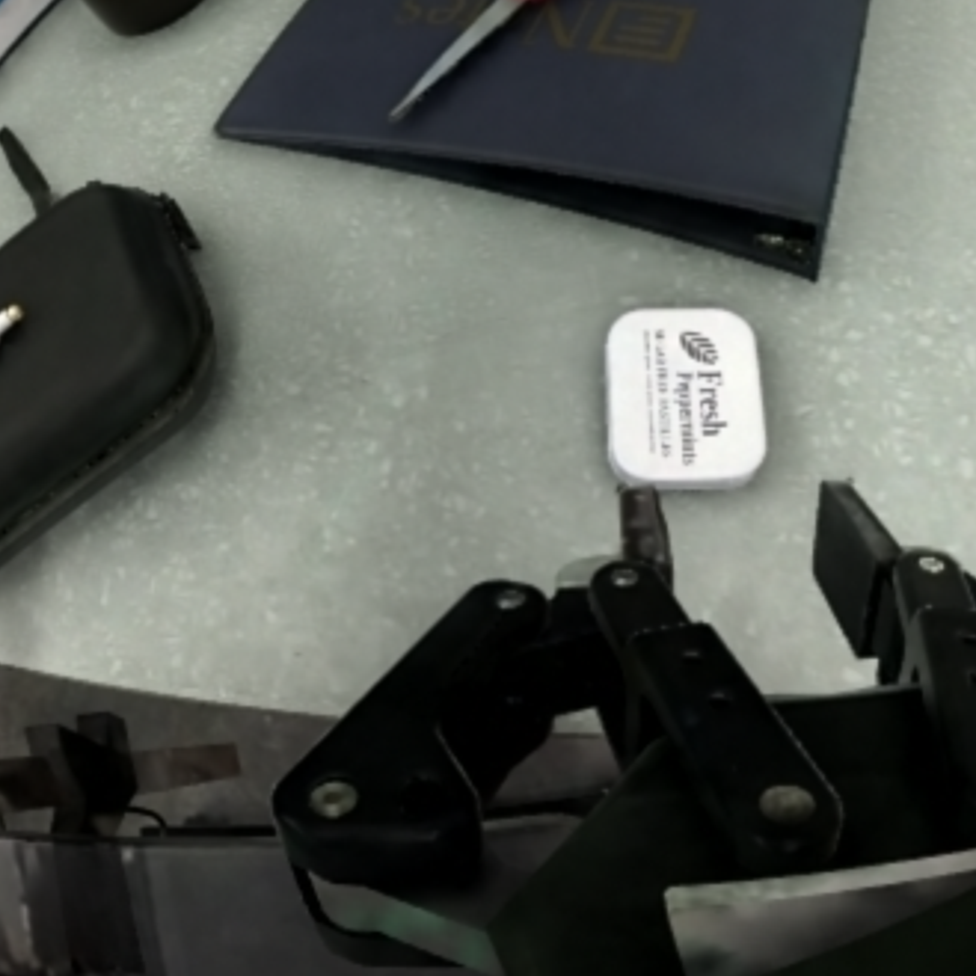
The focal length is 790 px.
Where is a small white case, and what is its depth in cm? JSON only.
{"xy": [674, 399], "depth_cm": 24.6}
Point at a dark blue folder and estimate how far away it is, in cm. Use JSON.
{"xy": [749, 96], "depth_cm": 26.4}
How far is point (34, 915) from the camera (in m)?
0.162
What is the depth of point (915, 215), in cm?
28.7
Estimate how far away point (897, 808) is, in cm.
7.7
